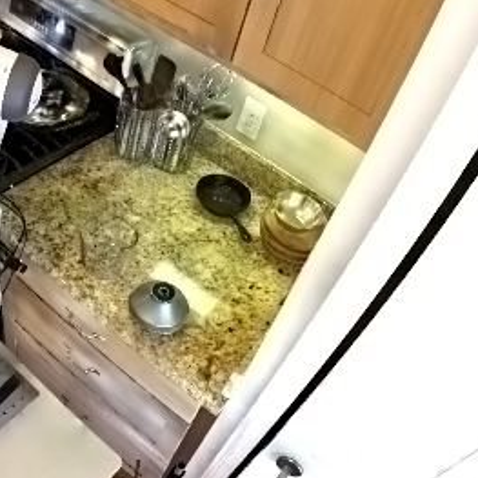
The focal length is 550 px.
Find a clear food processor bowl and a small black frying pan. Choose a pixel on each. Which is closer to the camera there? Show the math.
Clear food processor bowl: pixel (104, 239), depth ≈ 131.4 cm
Small black frying pan: pixel (219, 197), depth ≈ 155.2 cm
Compare the depths: 131.4 < 155.2
Closer: clear food processor bowl
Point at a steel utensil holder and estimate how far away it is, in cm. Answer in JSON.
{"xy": [133, 149], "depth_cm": 154.0}
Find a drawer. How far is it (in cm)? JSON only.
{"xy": [139, 422], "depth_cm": 139.1}
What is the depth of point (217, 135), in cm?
160.8
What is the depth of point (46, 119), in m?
1.452
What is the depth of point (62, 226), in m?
1.324
